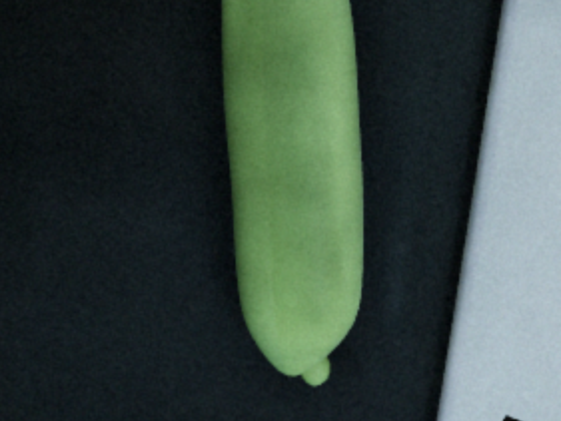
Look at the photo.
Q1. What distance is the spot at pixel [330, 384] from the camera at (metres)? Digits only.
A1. 0.215

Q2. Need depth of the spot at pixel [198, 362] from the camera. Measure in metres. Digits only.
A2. 0.218

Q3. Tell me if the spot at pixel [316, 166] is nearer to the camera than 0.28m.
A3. yes

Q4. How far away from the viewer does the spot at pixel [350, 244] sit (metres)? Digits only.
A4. 0.191

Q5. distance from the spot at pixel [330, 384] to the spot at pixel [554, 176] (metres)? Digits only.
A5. 0.057

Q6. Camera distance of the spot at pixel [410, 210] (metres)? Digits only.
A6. 0.205

